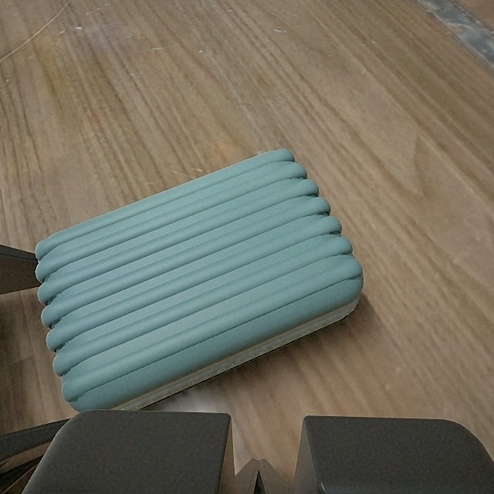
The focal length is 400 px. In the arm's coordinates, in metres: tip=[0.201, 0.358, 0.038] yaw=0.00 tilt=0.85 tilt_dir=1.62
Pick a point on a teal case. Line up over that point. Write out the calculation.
Teal case: pixel (162, 309)
Where the gripper would land: (258, 467)
Gap right in the picture: about -0.033 m
Gap up in the picture: about 0.049 m
Picture right, in the arm's axes = (cos(yaw), sin(yaw)) = (cos(0.00), sin(0.00)) = (1.000, 0.000)
Picture up, in the arm's axes = (-sin(yaw), cos(yaw)) = (0.000, 1.000)
Move = gap right * picture right + gap up * picture up = -0.033 * (1.000, 0.000) + 0.049 * (0.000, 1.000) = (-0.033, 0.049) m
Goal = tip + move = (0.201, 0.358) + (-0.033, 0.049) = (0.168, 0.407) m
Length of the move = sqrt((-0.033)^2 + 0.049^2) = 0.059 m
Lined up before the move (within 0.02 m)? 0.059 >= 0.02, so no
